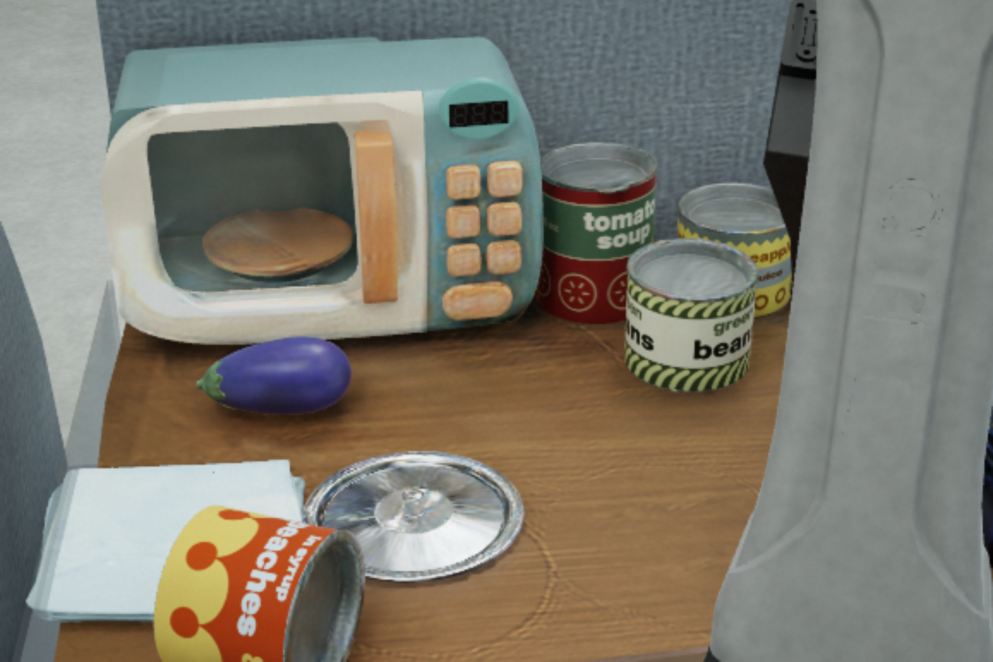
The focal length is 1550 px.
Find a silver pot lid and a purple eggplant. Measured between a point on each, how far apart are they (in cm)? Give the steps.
Silver pot lid: pixel (381, 503), depth ≈ 70.6 cm
Purple eggplant: pixel (270, 381), depth ≈ 75.6 cm
Difference in the image plane ≈ 8.0 cm
Depth difference = 75.6 - 70.6 = 5.0 cm
Distance = sqrt(difference in the image plane^2 + depth difference^2) = sqrt(8.0^2 + 5.0^2) = 9.4 cm
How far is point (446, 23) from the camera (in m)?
0.888
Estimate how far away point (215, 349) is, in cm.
83.8
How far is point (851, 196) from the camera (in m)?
0.335
